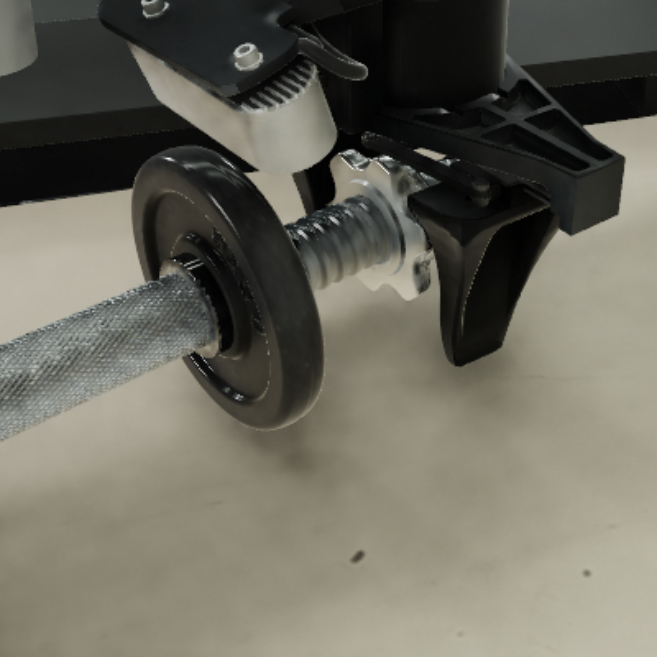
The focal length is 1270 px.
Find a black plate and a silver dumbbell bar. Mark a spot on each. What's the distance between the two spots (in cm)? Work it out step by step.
Black plate: pixel (284, 367), depth ≈ 36.9 cm
Silver dumbbell bar: pixel (140, 337), depth ≈ 37.1 cm
Offset in the image plane ≈ 4.3 cm
Depth offset = 37.1 − 36.9 = 0.2 cm
Distance = √(offset in the image plane² + depth offset²) = √(4.3² + 0.2²) = 4.3 cm
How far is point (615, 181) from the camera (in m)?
0.360
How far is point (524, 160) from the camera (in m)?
0.357
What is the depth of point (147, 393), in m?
0.432
